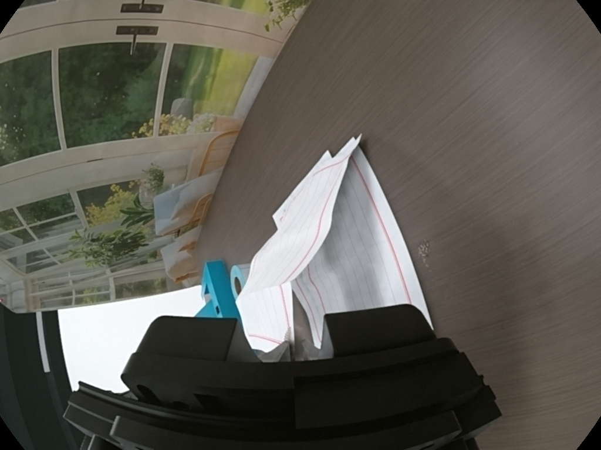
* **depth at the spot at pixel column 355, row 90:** 27 cm
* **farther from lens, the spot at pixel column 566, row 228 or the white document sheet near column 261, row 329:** The white document sheet near column 261, row 329
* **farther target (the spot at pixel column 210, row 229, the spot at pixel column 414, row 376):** The spot at pixel column 210, row 229
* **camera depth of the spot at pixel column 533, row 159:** 12 cm
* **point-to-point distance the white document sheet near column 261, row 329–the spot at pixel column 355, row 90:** 29 cm
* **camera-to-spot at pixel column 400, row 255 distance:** 24 cm
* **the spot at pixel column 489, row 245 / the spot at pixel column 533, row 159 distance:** 8 cm
